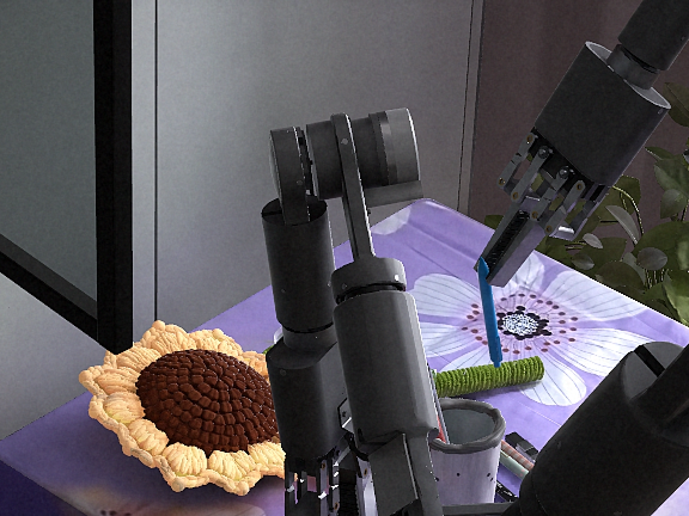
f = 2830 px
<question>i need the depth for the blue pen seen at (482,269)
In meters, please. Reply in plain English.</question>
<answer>From the lens, the blue pen seen at (482,269) is about 2.31m away.</answer>
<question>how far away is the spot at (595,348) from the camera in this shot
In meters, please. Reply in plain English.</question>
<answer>The spot at (595,348) has a depth from the camera of 2.69m.</answer>
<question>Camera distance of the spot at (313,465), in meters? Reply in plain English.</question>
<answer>The spot at (313,465) has a depth from the camera of 2.10m.</answer>
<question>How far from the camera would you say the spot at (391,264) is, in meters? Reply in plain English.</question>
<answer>Relative to the camera, the spot at (391,264) sits at a depth of 1.97m.</answer>
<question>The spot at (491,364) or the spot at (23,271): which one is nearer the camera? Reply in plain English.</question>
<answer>Of the spot at (491,364) and the spot at (23,271), the camera is closer to the spot at (23,271).</answer>
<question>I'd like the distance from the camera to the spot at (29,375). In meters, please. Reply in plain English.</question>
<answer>The photo places the spot at (29,375) at a depth of 2.87m.</answer>
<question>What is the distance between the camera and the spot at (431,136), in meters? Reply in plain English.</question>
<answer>The spot at (431,136) sits 3.28m from the camera.</answer>
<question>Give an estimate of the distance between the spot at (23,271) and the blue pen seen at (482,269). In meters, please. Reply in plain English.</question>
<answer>The spot at (23,271) and the blue pen seen at (482,269) are 0.40m apart.</answer>
